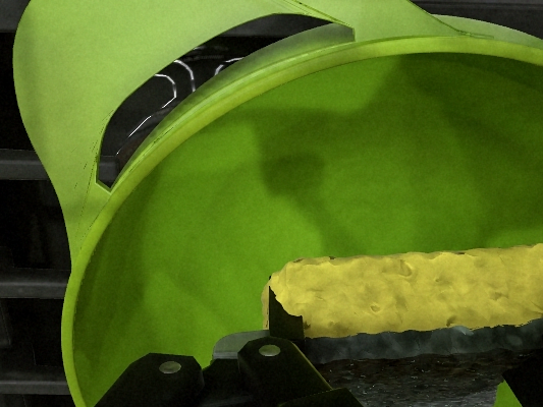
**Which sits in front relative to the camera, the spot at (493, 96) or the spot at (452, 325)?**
spot at (452, 325)

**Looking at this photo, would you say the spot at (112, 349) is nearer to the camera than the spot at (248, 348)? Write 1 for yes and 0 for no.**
0

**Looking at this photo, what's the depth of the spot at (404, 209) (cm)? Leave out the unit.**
24.5

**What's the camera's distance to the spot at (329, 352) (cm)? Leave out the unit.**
13.3

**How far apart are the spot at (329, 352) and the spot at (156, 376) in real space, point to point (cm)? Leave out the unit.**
4.0

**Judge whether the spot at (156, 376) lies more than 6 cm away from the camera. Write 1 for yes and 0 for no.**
1

